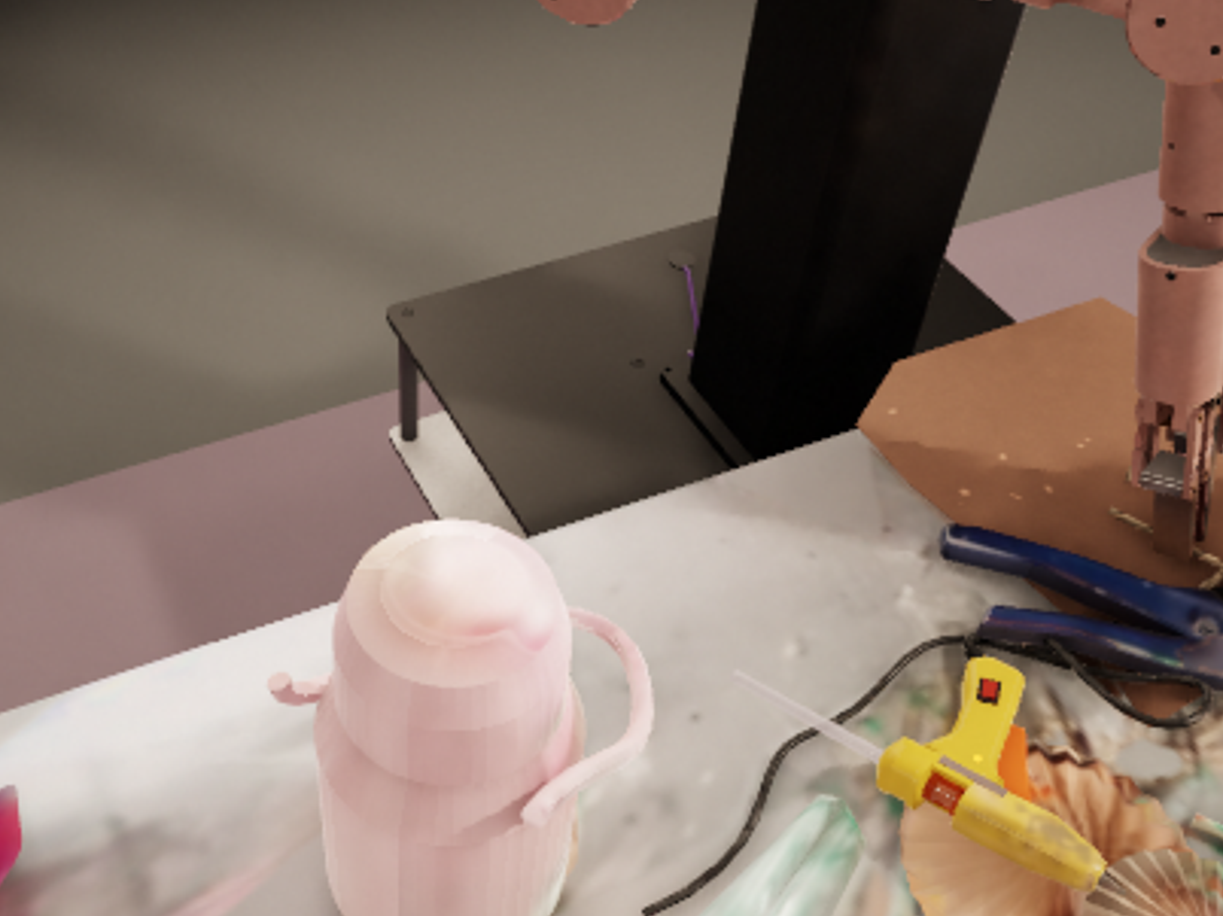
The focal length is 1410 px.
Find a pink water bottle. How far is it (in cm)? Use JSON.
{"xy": [524, 838], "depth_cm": 56.1}
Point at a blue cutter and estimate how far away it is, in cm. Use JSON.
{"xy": [1163, 628], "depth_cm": 76.7}
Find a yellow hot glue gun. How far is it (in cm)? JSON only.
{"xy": [978, 798], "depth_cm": 66.1}
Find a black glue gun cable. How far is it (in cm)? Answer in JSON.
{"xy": [1148, 677], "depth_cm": 74.4}
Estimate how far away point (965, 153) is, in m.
1.05
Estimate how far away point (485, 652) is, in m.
0.51
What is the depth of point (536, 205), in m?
2.07
